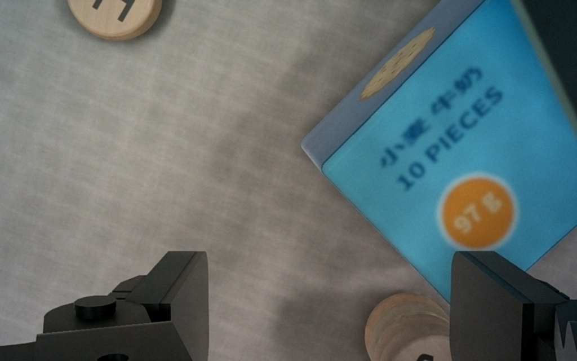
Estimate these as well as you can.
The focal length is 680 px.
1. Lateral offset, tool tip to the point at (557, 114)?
right by 5.1 cm
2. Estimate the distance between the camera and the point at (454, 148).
roughly 15.0 cm
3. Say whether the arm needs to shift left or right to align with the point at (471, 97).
right
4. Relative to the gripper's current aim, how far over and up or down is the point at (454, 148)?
right by 2.9 cm / up by 2.8 cm
